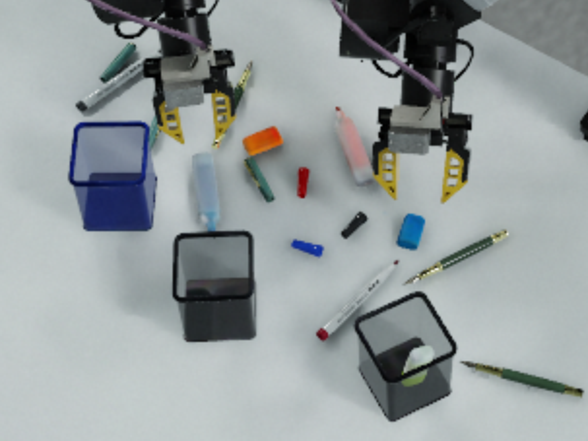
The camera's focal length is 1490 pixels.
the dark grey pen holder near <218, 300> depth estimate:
1.5 meters
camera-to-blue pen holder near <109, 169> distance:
1.7 meters
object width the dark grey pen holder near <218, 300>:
0.1 meters
